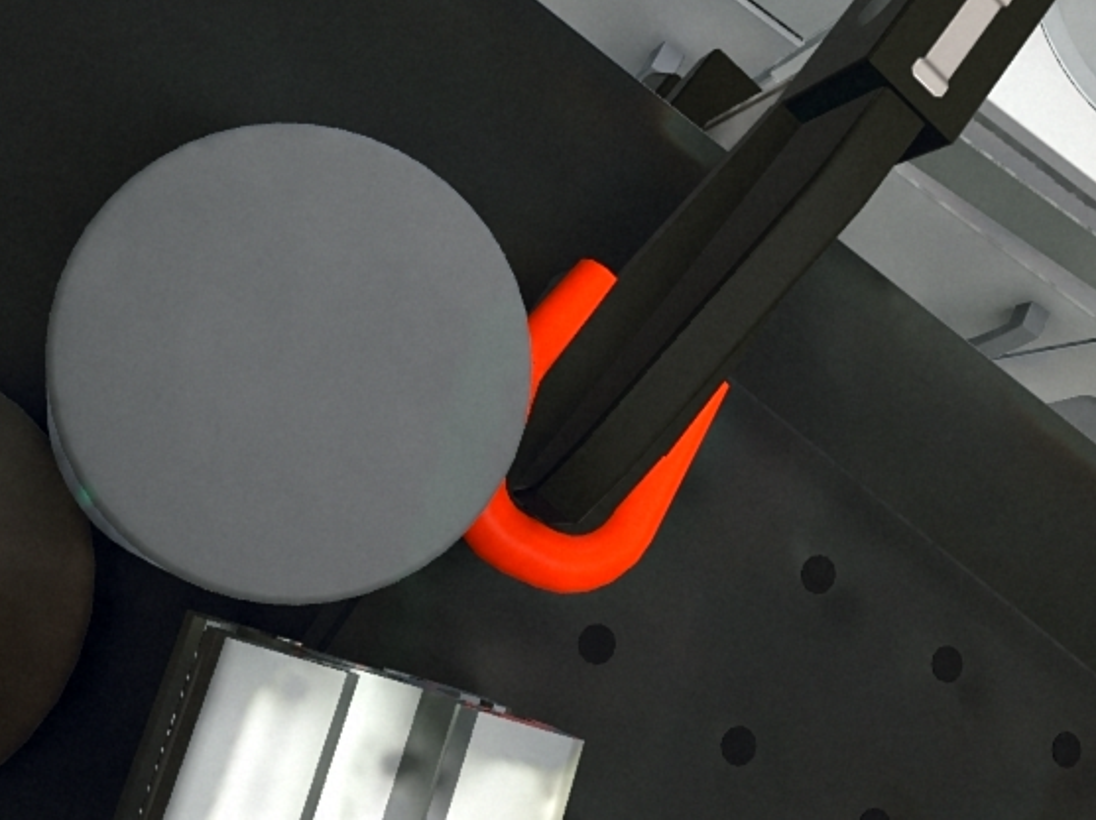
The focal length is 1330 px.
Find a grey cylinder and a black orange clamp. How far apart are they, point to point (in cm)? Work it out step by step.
Grey cylinder: pixel (307, 362), depth ≈ 12.1 cm
Black orange clamp: pixel (902, 87), depth ≈ 16.5 cm
Offset across the image ≈ 7.4 cm
Depth offset = 16.5 - 12.1 = 4.4 cm
Distance = sqrt(offset across the image^2 + depth offset^2) = sqrt(7.4^2 + 4.4^2) = 8.6 cm
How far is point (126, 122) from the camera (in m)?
0.181
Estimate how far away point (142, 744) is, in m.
0.155
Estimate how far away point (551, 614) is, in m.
0.181
